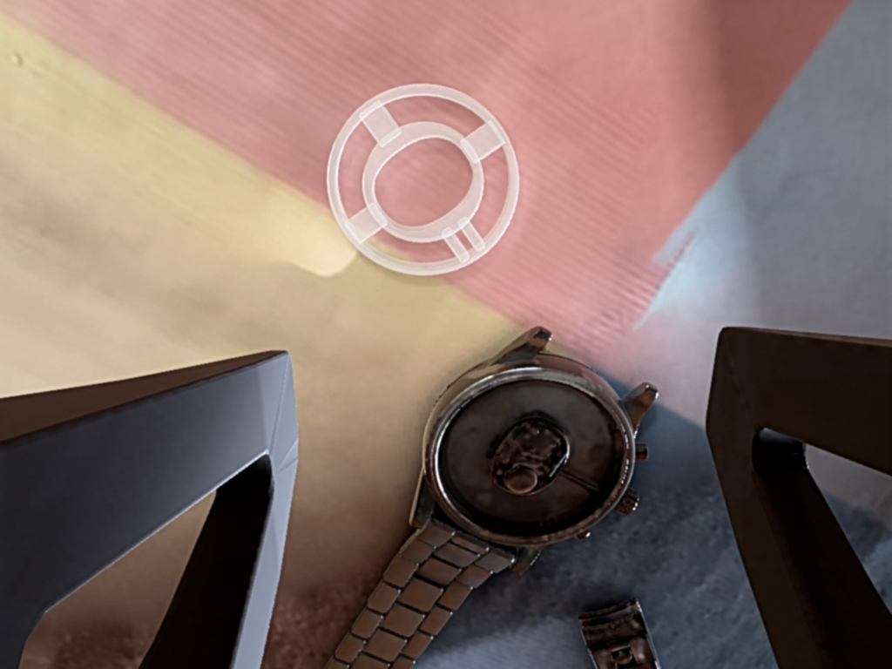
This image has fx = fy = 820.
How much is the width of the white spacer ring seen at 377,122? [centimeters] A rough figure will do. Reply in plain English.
The real-world width of the white spacer ring seen at 377,122 is close to 4 centimeters.

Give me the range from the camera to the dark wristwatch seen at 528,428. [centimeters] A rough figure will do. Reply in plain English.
The range from the camera to the dark wristwatch seen at 528,428 is 17 centimeters.

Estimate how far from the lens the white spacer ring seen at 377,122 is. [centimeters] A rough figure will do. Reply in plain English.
The white spacer ring seen at 377,122 appears at a camera distance of 15 centimeters.

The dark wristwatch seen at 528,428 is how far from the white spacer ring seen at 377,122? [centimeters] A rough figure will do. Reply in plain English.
The segment joining the white spacer ring seen at 377,122 and the dark wristwatch seen at 528,428 has a length of 7 centimeters.

